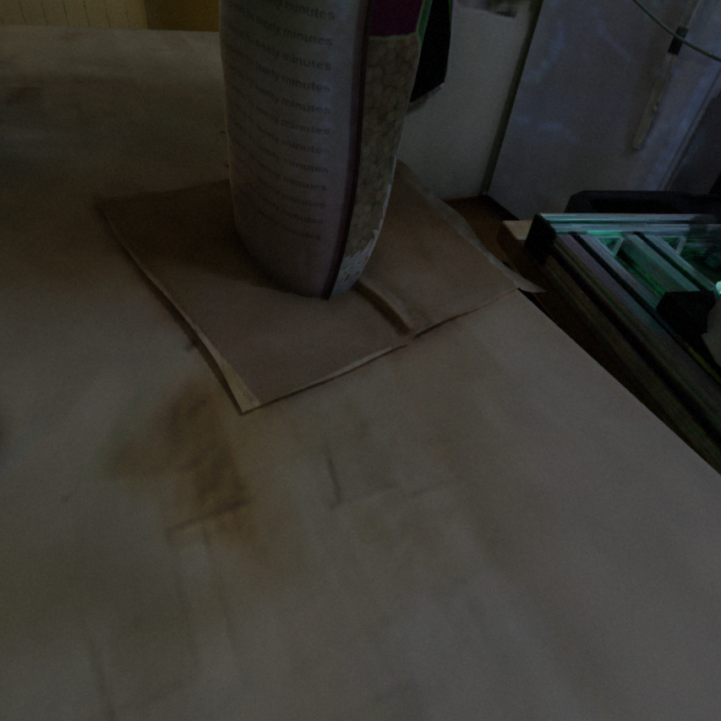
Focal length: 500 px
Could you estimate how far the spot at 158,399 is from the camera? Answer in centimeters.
about 17.9 cm
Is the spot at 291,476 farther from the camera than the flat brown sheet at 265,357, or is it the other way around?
the flat brown sheet at 265,357
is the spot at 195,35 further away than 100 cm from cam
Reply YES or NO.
NO
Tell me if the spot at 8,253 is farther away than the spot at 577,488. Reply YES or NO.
YES
